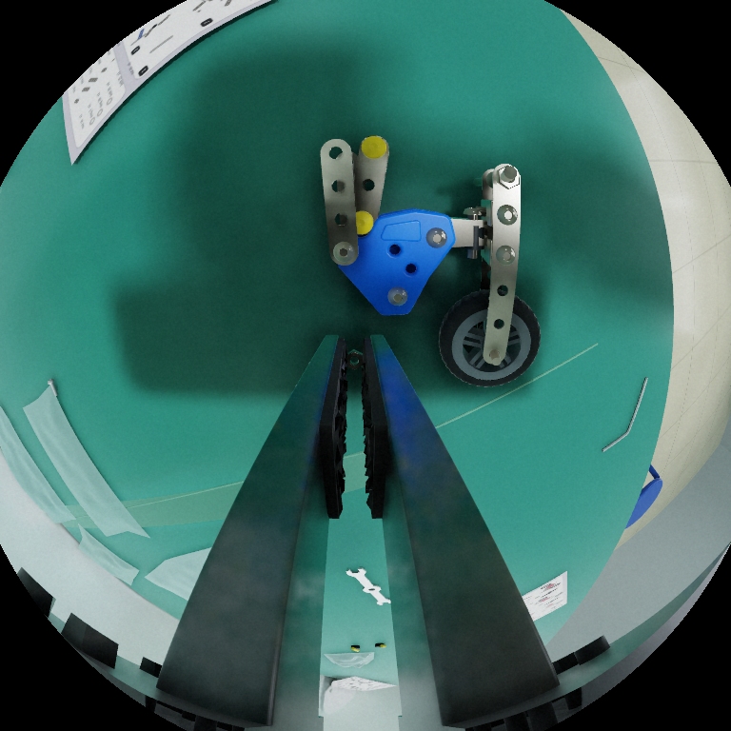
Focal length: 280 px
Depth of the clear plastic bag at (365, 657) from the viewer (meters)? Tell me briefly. Maybe 0.254 metres.
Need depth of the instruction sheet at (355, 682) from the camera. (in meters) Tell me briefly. Estimated at 0.410 metres.
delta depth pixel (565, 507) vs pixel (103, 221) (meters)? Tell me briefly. About 0.071 metres.
